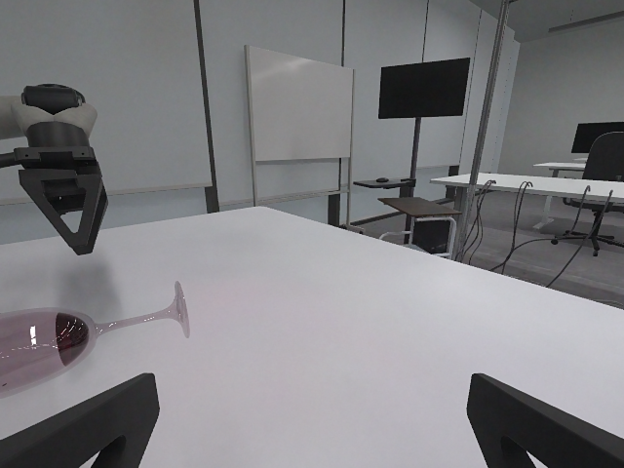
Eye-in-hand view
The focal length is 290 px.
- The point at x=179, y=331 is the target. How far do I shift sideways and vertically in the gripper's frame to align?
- Go 0.176 meters left and 0.158 meters down.
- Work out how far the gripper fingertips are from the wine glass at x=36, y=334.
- Close to 0.329 meters.
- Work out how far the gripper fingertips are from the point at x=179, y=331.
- Close to 0.362 meters.
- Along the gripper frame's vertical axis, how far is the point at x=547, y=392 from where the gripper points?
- It's 0.161 meters down.
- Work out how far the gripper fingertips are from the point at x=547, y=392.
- Close to 0.334 meters.
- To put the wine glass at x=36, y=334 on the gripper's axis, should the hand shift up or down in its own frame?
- Move down.
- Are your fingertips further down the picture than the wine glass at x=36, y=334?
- Yes.
